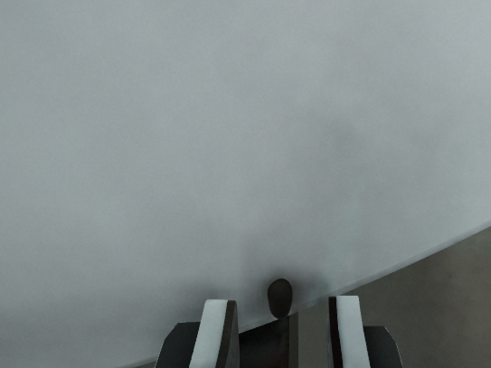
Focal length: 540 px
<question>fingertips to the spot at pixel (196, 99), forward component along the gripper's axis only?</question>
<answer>0.8 centimeters forward.</answer>
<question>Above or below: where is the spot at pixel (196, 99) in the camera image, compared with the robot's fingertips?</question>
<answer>Above.</answer>
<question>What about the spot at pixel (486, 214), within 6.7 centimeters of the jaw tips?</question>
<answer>yep</answer>
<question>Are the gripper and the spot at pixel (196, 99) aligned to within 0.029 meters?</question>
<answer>nope</answer>
